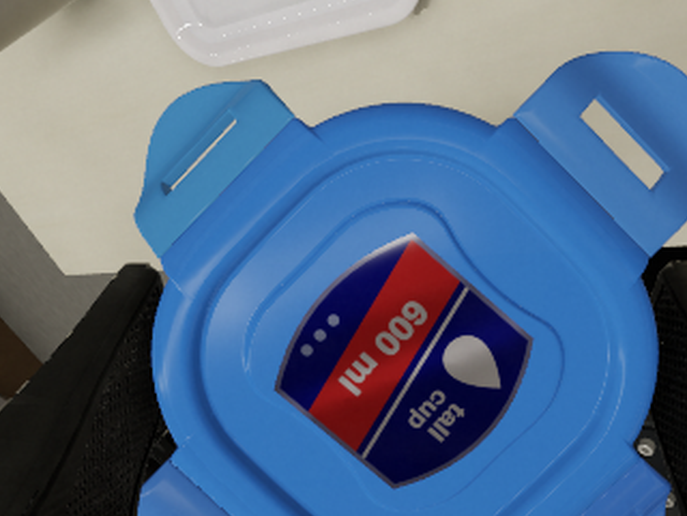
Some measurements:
Q1. which one closer to camera, the spot at pixel (159, 461) or the blue lid @ (303, 334)?
A1. The blue lid @ (303, 334) is the nearer one.

Q2. please estimate depth for the spot at pixel (585, 7)
A2. Roughly 324 millimetres.

Q3. How far away from the viewer does the spot at pixel (202, 78) sit?
A3. About 505 millimetres from the camera.

Q4. depth from camera for the spot at pixel (112, 160)
A4. Depth: 635 millimetres.

